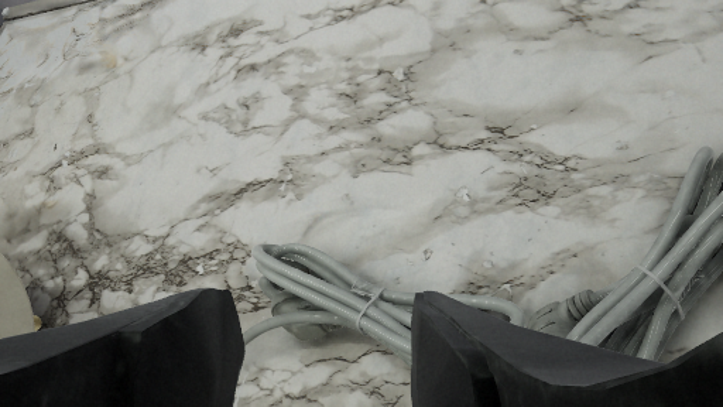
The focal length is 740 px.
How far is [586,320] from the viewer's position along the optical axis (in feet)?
1.127

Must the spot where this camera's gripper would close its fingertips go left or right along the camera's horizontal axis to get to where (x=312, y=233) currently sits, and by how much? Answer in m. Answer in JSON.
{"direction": "left", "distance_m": 0.027}

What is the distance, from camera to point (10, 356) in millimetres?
58

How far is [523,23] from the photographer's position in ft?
1.642

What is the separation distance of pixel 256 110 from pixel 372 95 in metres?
0.109

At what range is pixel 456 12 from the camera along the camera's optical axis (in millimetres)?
536

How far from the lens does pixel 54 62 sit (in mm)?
801

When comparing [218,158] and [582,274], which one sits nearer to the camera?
[582,274]

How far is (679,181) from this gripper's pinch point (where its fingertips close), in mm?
339

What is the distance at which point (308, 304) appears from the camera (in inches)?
17.50

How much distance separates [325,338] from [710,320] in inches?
8.73

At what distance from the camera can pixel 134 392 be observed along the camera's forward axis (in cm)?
7.2

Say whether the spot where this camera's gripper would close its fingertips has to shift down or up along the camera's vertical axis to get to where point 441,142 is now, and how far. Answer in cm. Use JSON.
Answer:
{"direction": "up", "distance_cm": 5.3}

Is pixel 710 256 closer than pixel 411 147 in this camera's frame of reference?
Yes

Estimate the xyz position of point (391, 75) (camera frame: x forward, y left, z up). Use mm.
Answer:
(539, -22, 94)

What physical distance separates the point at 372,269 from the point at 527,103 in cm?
14.5

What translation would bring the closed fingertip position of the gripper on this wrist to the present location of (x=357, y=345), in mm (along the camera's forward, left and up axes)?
(340, -5, -75)

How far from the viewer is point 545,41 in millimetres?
484

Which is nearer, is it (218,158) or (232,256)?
(232,256)

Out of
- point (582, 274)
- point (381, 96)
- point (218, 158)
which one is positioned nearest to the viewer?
point (582, 274)

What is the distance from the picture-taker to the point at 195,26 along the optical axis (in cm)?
69.7

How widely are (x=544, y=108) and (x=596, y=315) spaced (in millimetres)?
163

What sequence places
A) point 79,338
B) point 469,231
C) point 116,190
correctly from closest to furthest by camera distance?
point 79,338
point 469,231
point 116,190

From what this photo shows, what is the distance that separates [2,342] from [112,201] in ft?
1.976

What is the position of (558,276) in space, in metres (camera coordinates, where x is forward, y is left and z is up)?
(0.406, -0.109, -0.040)

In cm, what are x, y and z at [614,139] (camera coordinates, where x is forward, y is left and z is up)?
(42.7, -14.7, 3.7)

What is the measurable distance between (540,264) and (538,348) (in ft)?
1.195
